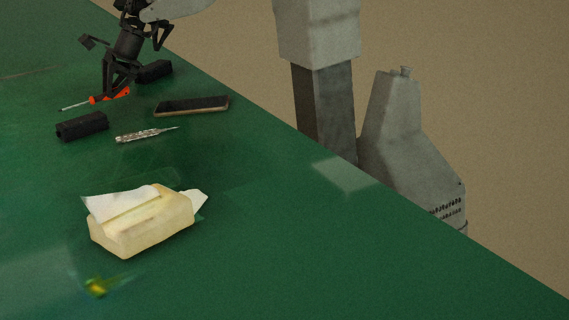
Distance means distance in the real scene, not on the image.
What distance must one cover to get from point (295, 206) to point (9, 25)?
73.12 inches

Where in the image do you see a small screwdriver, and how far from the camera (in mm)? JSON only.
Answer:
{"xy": [141, 134], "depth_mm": 1491}

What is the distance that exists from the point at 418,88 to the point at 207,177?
2.997ft

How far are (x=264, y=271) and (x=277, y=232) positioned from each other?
0.106 m

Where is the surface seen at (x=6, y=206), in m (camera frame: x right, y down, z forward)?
(-0.502, 0.083, 1.281)

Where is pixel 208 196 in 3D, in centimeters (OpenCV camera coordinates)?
(-13.2, 6.3, 123.4)

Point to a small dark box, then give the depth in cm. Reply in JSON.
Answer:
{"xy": [152, 74], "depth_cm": 182.7}

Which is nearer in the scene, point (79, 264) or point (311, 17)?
point (79, 264)

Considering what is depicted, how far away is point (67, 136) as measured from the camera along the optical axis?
1518 mm

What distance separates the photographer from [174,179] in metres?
1.308

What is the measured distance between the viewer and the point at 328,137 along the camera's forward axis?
187.4cm

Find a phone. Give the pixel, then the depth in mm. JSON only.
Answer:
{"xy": [220, 102], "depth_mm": 1616}

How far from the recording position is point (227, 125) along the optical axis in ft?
4.979

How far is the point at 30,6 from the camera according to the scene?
2885 millimetres

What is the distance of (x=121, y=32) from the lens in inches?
61.93

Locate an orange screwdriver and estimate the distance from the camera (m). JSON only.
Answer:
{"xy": [99, 98], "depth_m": 1.600}

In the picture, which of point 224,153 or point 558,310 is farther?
point 224,153

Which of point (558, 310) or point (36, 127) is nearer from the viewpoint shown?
point (558, 310)

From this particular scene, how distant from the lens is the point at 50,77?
77.24 inches

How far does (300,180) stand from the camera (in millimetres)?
1251

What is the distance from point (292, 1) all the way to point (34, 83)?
75.3 centimetres

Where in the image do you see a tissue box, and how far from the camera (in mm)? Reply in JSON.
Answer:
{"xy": [130, 225], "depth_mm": 1076}
